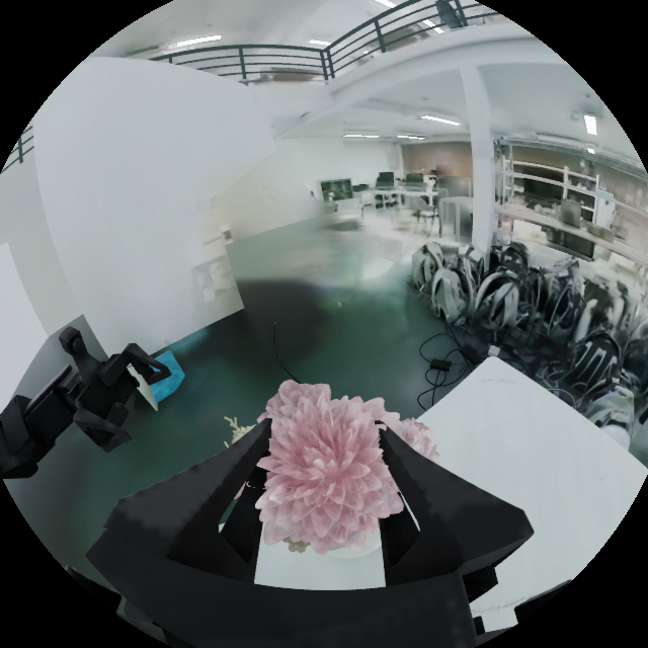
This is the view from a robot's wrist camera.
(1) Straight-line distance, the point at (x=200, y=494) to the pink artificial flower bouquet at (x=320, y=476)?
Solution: I'd say 48 millimeters.
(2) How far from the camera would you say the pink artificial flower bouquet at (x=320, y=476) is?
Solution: Looks like 78 millimeters.
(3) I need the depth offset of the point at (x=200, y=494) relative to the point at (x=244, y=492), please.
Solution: Something like -35 millimeters.
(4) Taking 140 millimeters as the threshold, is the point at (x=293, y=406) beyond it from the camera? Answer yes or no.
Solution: no
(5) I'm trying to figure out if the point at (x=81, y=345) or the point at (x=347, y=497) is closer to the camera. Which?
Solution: The point at (x=347, y=497) is closer.
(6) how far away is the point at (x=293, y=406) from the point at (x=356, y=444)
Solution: Roughly 38 millimeters.
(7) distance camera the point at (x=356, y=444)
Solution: Looks like 81 millimeters.
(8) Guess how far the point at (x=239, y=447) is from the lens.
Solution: I'd say 69 millimeters.
